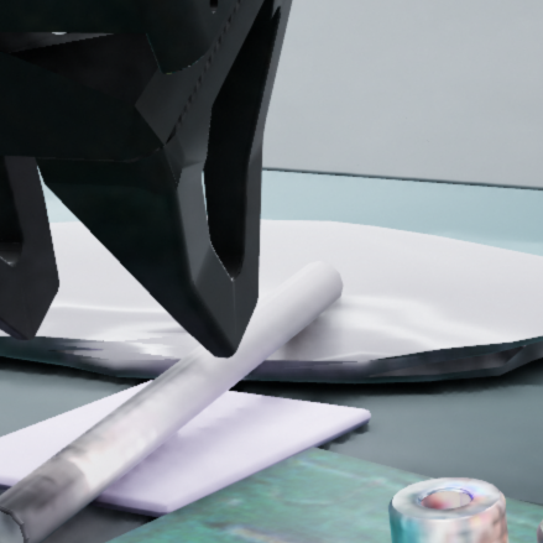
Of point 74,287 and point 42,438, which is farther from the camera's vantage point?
point 74,287

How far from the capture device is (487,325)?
0.433 metres

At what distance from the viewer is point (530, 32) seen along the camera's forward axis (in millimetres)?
682

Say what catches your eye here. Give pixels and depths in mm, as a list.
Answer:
- slender whitish rod [301,298]: 422 mm

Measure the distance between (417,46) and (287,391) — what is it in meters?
0.299

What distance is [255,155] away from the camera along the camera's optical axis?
13.60 inches

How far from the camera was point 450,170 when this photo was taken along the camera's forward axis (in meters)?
0.708

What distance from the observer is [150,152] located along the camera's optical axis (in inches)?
11.14

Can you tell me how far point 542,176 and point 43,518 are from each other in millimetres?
389

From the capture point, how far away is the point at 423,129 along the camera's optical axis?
712mm

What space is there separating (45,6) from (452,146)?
1.471 ft

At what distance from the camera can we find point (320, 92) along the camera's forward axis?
733mm

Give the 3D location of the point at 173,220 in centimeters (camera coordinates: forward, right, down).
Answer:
(29.7, -1.4, -0.7)

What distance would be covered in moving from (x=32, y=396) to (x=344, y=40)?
1.051 ft

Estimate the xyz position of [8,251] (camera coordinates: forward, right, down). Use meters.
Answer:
(0.368, -0.046, -0.003)

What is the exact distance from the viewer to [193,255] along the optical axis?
318mm
